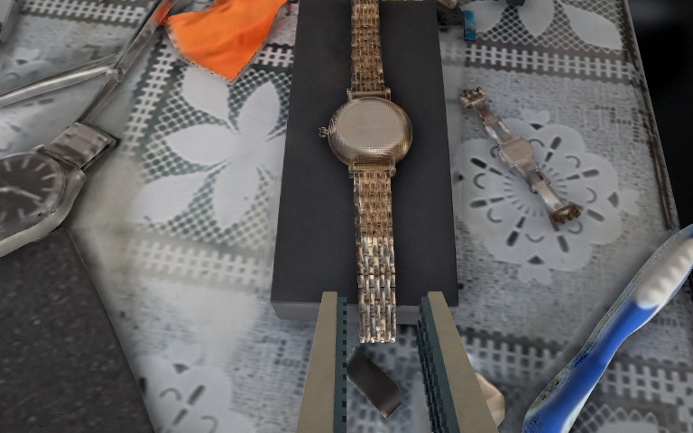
The remaining forward travel before the fingers are even with the metal tweezers is 133mm.
The arm's lateral step to align the jaws with the gold watch at (x=352, y=133) is 9mm to the left.
To reach the spot at pixel (x=292, y=269), the hand has to go left.
